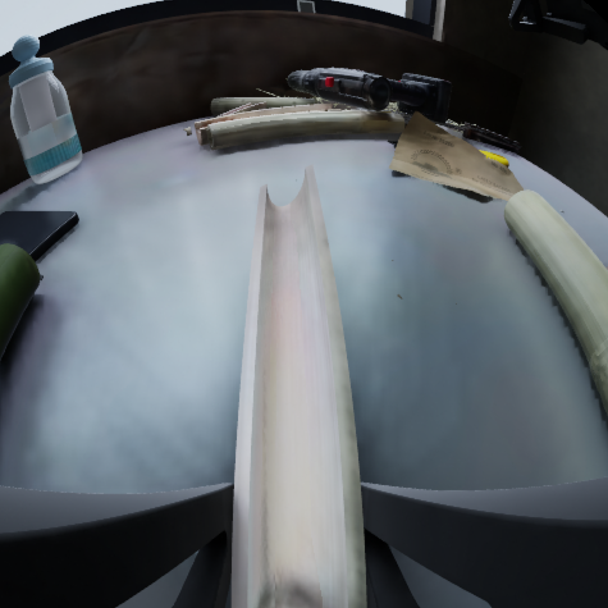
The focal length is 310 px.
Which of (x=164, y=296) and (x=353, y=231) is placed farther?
(x=353, y=231)

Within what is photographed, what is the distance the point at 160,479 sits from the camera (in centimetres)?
8.3

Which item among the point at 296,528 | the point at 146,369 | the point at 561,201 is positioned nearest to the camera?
the point at 296,528

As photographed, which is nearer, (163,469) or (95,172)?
(163,469)

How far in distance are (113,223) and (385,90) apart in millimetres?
360

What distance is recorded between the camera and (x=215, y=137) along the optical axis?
10.93 inches

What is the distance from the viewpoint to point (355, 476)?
0.060 m

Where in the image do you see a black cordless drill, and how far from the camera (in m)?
(370, 97), 0.327 m

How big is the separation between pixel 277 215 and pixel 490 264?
138 millimetres

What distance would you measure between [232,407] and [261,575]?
0.060 m

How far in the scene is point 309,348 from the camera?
0.098 m

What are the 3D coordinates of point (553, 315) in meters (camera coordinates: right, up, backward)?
(0.155, -0.003, -0.146)

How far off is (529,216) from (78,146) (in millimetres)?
510

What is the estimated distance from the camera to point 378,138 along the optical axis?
0.348 m

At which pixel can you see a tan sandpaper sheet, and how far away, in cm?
(435,152), 28.5 cm

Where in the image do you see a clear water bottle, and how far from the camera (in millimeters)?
(51, 132), 250 millimeters

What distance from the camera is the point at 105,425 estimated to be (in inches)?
3.69

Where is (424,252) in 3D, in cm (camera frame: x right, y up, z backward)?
(7.3, 3.2, -17.5)

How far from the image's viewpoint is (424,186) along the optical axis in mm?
248

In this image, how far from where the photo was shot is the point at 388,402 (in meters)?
0.108

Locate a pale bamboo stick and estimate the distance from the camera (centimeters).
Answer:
(344, 122), 32.8 centimeters
